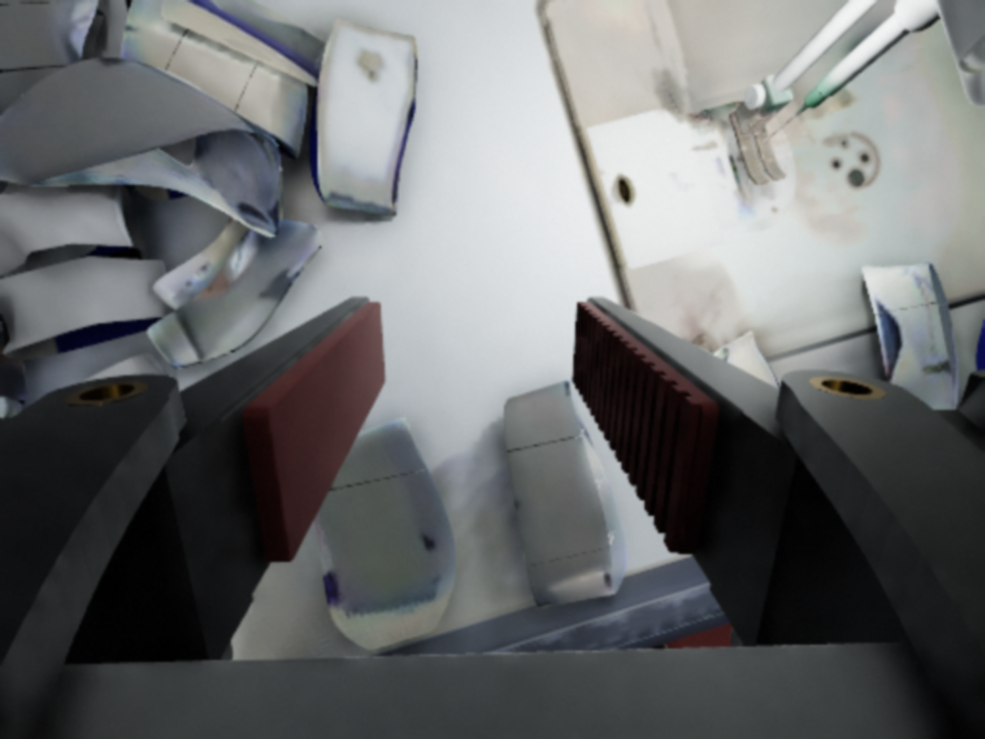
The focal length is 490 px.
For the jaws to reach the spot at (691, 568), they need to travel 9.5 centimeters right, 12.2 centimeters down and 5.6 centimeters forward.
For the fingertips to be even with the curved strip @ (93, 314), the arm must advance 7.2 centimeters.
Straight-line range from the fingertips to the spot at (485, 356): 9.5 centimeters.
Looking through the wrist camera, the vertical separation between the gripper's forward line and the spot at (349, 118) is 6.7 centimeters up.
